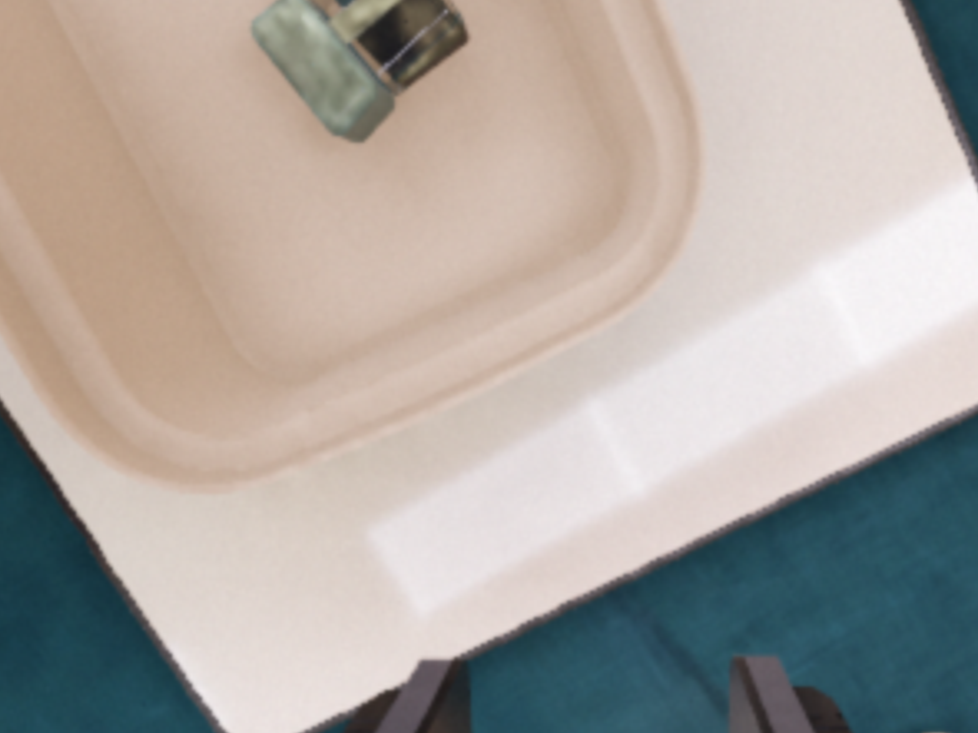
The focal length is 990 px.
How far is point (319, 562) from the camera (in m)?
0.238
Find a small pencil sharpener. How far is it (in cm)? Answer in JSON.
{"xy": [319, 44], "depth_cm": 18.7}
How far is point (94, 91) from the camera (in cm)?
20.7
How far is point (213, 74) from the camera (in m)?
0.210
